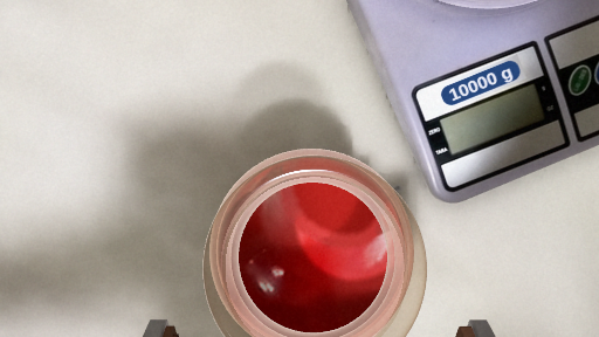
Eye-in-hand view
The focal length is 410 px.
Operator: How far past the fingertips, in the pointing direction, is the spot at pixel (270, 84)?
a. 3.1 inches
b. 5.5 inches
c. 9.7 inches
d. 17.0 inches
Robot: b
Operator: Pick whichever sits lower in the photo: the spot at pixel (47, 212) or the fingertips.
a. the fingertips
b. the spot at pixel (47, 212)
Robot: a
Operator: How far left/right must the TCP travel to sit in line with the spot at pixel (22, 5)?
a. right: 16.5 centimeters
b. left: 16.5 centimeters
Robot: b
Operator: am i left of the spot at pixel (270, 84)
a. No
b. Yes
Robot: a
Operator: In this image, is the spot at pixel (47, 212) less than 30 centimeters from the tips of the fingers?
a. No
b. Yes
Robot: b
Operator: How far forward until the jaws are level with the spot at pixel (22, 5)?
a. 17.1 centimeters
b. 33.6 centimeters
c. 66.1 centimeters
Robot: a
